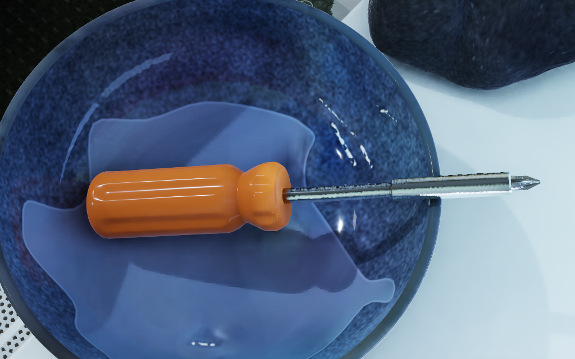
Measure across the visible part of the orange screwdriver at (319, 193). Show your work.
True size ≈ 18.8 cm
Edge pixels: (86, 205), (540, 183)
Size in the image = √((540 − 86)² + (205 − 183)²) = 455 px
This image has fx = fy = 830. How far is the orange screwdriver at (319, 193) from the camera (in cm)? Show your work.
Depth = focal length × true size ÷ size in the image = 830 × 18.8 ÷ 455 = 34.3 cm
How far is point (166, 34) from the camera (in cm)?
38.4
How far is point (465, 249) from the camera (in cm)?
40.2
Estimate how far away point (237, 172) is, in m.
0.352
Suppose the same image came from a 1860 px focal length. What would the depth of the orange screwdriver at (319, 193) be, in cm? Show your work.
Depth = focal length × true size ÷ size in the image = 1860 × 18.8 ÷ 455 = 76.9 cm
